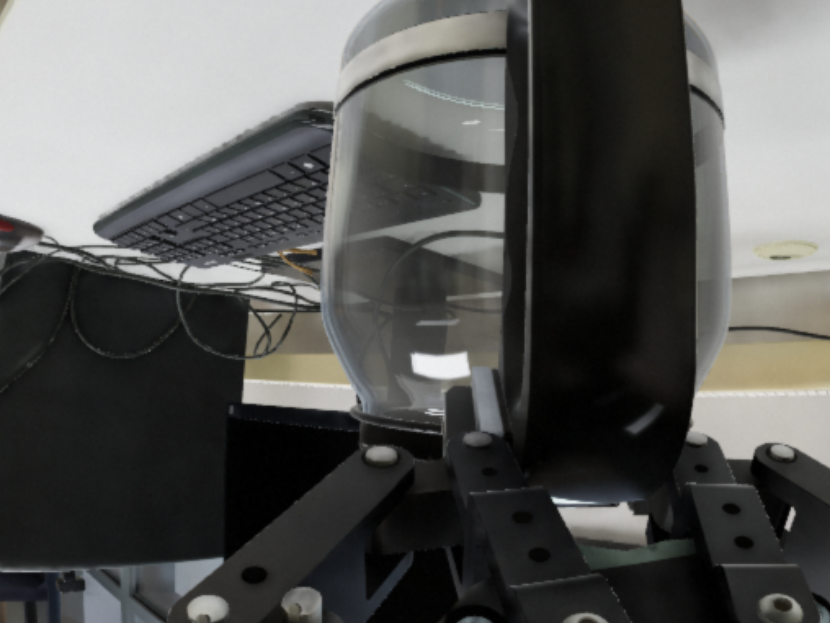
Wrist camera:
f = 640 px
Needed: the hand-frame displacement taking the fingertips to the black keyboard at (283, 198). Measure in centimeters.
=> 15.5 to the left, 0.9 up, 33.0 forward
